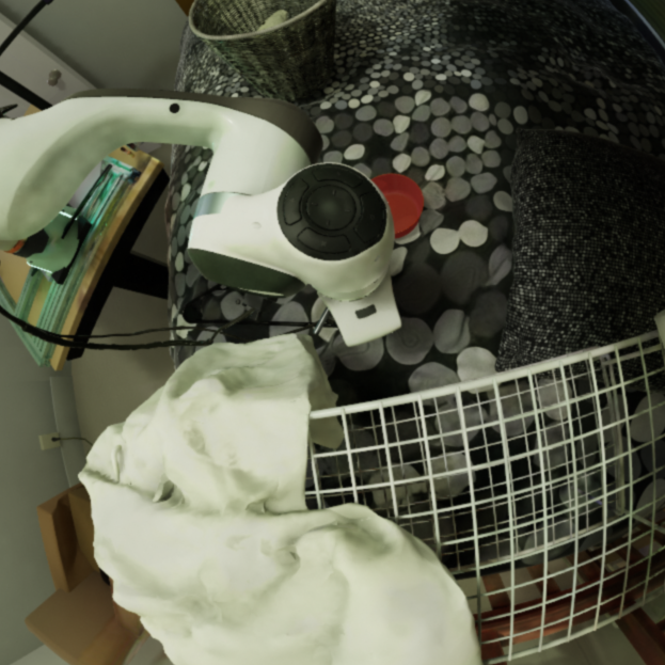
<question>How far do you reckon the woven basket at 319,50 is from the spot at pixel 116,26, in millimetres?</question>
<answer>1423</answer>
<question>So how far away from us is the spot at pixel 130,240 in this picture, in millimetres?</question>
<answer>757</answer>
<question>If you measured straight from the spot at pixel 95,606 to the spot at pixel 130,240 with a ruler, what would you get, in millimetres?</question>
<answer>1464</answer>
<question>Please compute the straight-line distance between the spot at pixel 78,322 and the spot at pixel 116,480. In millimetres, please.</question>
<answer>671</answer>
